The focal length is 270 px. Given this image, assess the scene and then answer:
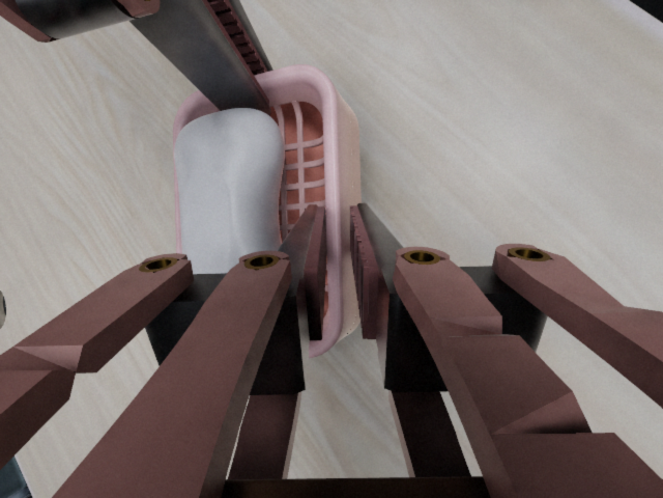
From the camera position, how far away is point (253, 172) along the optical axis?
4.01 inches

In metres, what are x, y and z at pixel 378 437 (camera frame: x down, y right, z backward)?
(0.111, 0.028, -0.159)

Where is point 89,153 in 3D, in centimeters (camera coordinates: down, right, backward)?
(-8.4, -21.2, -23.7)

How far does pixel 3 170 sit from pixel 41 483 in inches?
12.80

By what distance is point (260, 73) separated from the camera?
118mm

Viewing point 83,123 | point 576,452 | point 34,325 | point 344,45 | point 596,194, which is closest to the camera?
point 576,452

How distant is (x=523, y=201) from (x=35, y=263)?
16.25 inches

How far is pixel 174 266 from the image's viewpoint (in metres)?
0.05

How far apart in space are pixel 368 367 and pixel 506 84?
166 mm

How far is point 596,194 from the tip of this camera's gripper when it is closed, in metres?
0.12

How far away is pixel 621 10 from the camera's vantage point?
0.388ft

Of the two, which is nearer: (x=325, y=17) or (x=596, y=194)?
(x=596, y=194)

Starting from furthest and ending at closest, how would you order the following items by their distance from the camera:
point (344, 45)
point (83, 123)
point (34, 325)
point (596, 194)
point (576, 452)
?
point (34, 325), point (83, 123), point (344, 45), point (596, 194), point (576, 452)

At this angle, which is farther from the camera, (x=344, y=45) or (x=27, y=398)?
(x=344, y=45)

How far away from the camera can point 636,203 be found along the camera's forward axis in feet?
0.39

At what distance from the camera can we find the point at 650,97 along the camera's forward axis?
0.380 feet

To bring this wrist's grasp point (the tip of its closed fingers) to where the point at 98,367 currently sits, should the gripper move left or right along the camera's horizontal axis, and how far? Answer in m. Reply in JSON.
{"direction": "left", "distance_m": 0.029}

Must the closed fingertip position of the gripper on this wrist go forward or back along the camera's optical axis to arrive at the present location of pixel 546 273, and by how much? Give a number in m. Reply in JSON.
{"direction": "back", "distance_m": 0.070}

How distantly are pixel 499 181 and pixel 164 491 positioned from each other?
0.16m

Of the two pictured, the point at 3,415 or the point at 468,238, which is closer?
the point at 3,415

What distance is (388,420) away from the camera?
0.515ft

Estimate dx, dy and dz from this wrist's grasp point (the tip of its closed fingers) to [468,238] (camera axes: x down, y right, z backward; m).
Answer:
(0.002, 0.068, -0.030)

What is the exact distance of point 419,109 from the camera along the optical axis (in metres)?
0.15

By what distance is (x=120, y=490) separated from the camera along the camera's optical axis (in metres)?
0.02

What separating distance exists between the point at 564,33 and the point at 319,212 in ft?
0.47

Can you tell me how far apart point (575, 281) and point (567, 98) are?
135 millimetres

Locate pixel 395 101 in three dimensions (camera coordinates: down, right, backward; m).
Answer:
(-0.082, 0.035, -0.151)
